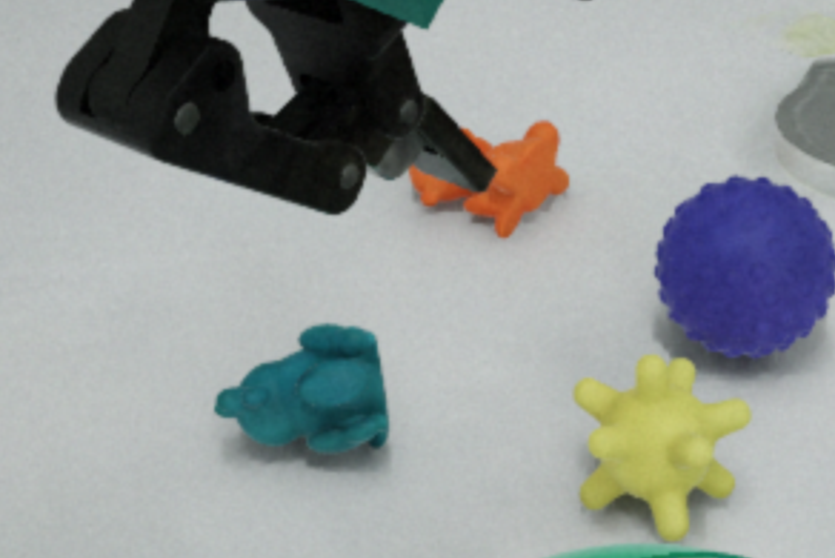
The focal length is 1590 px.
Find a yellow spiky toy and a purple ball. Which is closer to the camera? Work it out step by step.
Yellow spiky toy: pixel (636, 442), depth: about 63.1 cm
Purple ball: pixel (784, 261), depth: about 71.0 cm
Depths: 63.1 < 71.0
Closer: yellow spiky toy
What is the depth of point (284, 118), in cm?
31.7
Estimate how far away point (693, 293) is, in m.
0.719
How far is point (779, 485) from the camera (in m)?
0.675
